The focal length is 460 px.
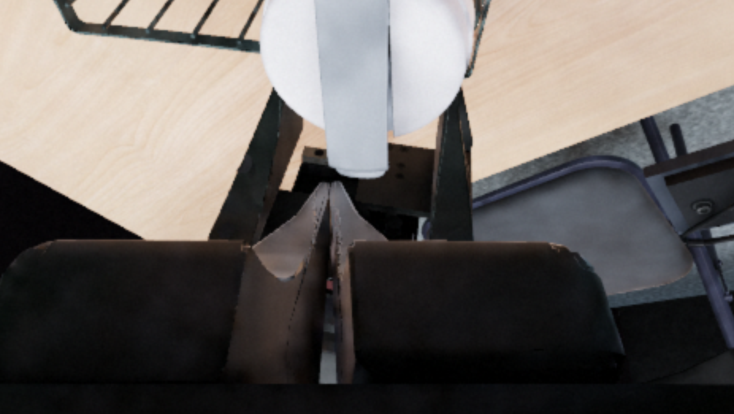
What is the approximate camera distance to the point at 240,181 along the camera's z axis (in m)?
0.22

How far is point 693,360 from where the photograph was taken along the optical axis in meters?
1.29

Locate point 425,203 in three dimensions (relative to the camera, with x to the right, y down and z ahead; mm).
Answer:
(31, -2, 246)

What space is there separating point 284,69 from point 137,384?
164 millimetres

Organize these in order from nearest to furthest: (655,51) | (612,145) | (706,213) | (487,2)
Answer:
(487,2), (655,51), (706,213), (612,145)

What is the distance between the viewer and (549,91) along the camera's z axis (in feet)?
1.19

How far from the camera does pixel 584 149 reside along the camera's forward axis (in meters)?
1.21

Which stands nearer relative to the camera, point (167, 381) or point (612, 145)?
point (167, 381)

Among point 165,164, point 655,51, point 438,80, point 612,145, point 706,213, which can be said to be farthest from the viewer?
point 612,145

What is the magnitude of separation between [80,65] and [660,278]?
0.93m

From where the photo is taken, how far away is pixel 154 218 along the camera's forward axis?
0.62 m

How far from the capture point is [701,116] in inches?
42.41

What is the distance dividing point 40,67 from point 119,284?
508 mm

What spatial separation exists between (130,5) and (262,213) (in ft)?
0.84

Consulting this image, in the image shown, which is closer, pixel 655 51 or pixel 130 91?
pixel 655 51

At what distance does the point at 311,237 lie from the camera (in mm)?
97

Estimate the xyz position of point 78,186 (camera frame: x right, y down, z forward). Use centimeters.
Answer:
(-38.1, -2.8, 58.8)

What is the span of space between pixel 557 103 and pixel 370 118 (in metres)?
0.25

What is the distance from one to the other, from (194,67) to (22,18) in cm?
15.0

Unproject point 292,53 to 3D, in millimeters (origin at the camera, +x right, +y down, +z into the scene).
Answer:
(-29, -59, 173)

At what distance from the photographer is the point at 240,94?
1.359 ft

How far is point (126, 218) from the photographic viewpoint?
0.64 metres

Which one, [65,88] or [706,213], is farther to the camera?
[65,88]
